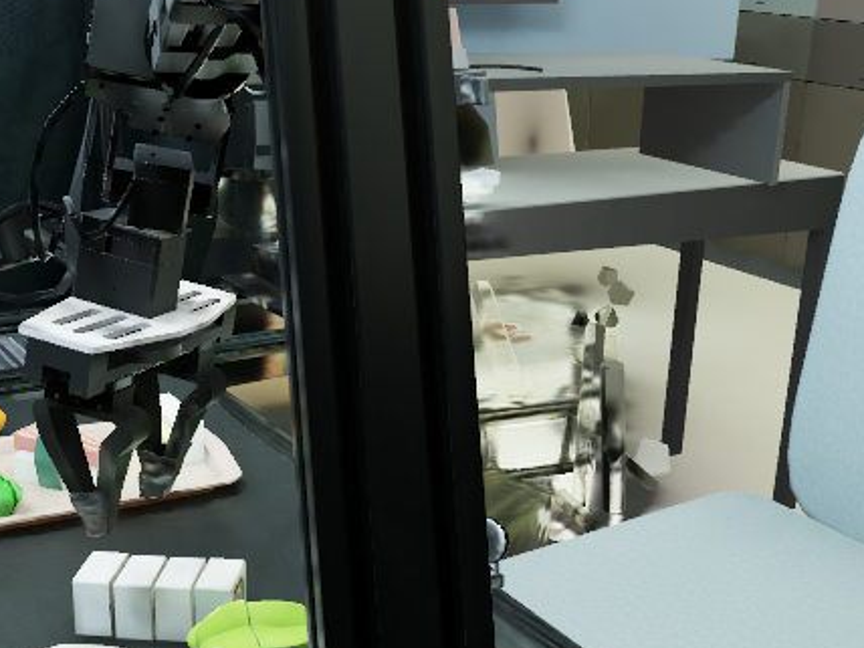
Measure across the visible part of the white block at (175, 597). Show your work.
Actual size ≈ 5.0 cm
Opposite edges: (168, 641), (182, 557)
Size in the image = sqrt((182 - 168)^2 + (641 - 557)^2) = 85 px
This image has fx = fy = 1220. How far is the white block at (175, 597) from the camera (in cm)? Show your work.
Distance = focal length * actual size / size in the image = 1220 * 5.0 / 85 = 71.8 cm
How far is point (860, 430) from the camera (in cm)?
130.5
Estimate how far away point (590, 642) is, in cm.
105.9
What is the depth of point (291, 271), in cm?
27.1
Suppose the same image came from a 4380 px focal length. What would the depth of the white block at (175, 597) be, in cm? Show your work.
Distance = focal length * actual size / size in the image = 4380 * 5.0 / 85 = 257.6 cm
